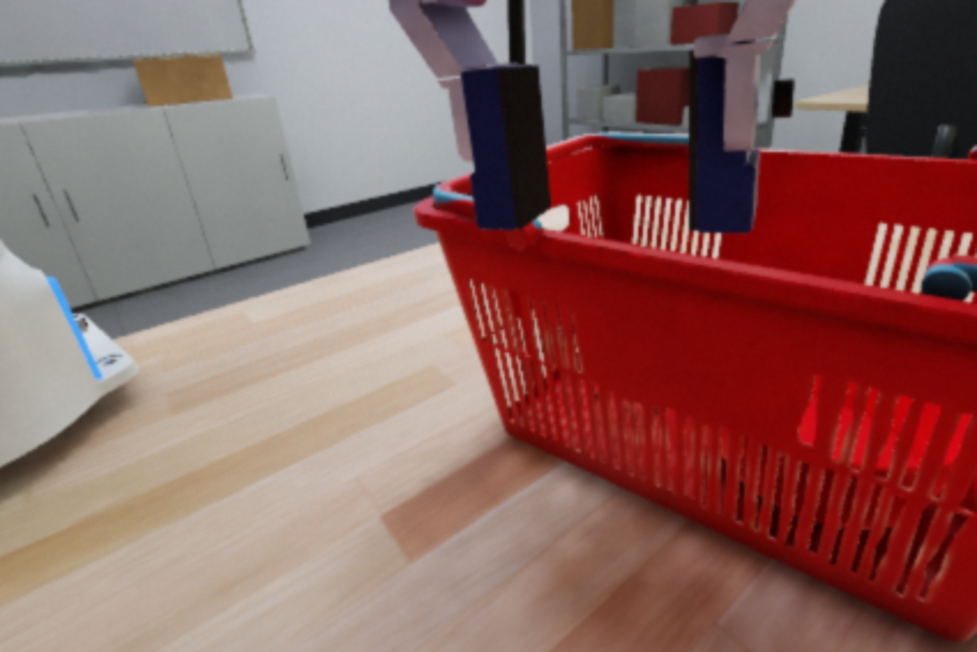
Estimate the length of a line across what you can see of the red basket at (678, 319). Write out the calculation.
Actual span: about 22.9 cm
Edges: (864, 601), (876, 154)
Span in the image = sqrt((876 - 864)^2 + (601 - 154)^2) = 447 px
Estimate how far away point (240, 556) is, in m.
0.255
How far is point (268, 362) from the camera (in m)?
0.418
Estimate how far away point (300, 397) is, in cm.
37.2
